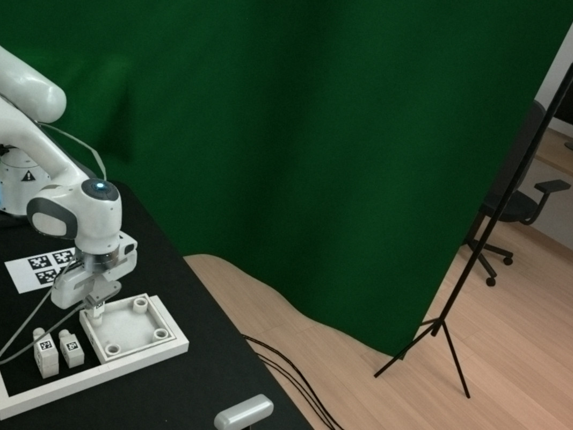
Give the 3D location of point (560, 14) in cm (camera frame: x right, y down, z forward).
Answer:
(83.0, -60.7, 155.8)

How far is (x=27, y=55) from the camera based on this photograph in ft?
5.454

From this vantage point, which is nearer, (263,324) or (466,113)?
(466,113)

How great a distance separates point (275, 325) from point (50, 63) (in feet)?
4.751

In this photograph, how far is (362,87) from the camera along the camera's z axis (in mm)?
1938

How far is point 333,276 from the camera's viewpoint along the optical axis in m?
2.285

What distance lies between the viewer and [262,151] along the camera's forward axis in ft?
7.610

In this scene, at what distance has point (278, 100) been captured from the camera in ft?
7.126

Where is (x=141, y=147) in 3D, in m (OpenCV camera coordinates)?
(-0.617, -0.287, 2.108)

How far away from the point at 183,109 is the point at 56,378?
4.537ft

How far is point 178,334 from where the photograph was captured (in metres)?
1.142

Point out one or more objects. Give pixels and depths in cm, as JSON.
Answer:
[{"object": "white leg", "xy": [74, 349], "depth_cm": 103.5}]

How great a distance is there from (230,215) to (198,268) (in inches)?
12.70

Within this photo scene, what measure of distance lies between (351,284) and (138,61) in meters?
1.303

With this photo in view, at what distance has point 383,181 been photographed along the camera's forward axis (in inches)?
80.04

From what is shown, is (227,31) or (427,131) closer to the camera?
(427,131)

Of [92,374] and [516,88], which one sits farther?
[516,88]

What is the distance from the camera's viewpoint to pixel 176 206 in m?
2.412
